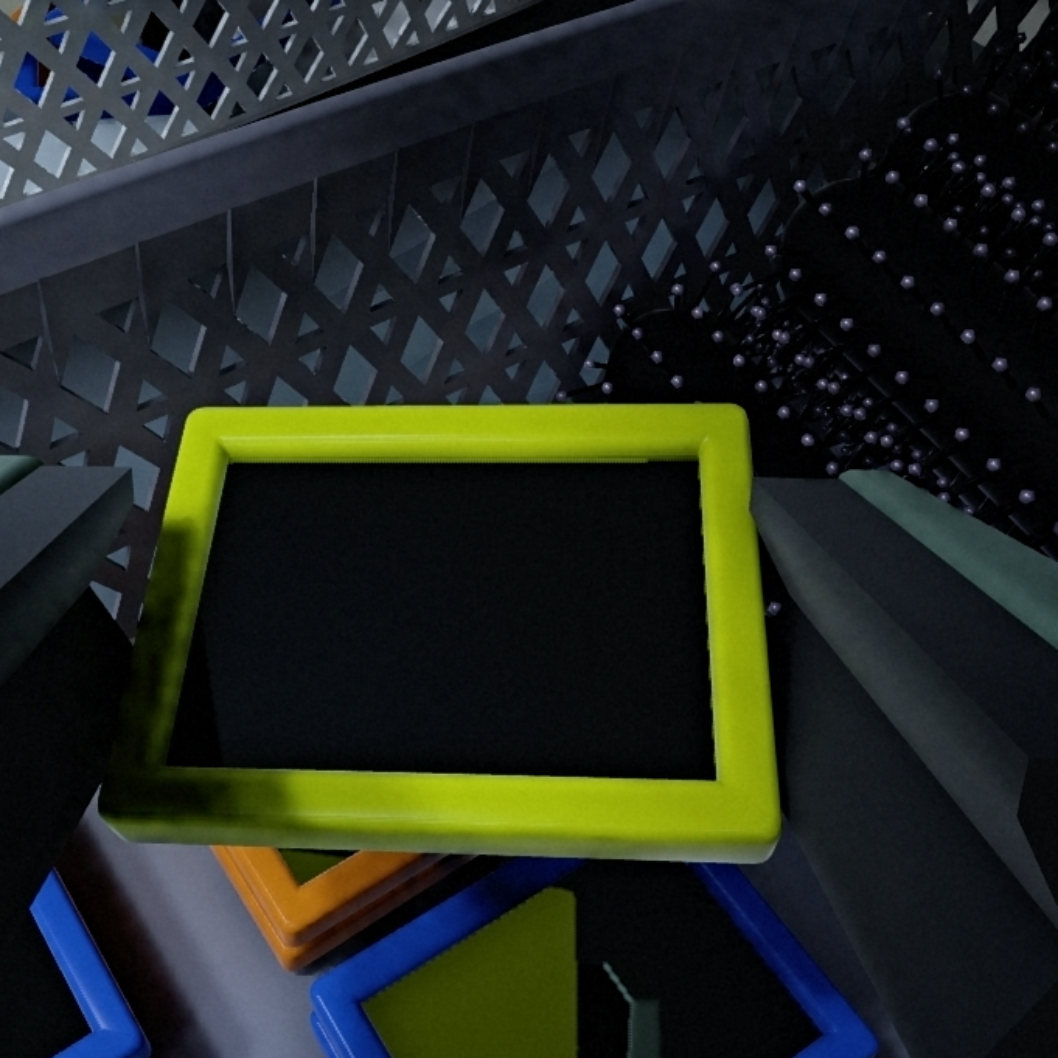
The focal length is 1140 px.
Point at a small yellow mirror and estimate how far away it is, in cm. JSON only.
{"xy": [533, 684], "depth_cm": 9.3}
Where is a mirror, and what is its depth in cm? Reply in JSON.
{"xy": [370, 911], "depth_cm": 14.3}
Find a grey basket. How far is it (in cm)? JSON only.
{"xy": [351, 168], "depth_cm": 14.5}
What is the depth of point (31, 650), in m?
0.085
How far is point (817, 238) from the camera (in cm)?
16.7
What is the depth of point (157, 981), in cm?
14.2
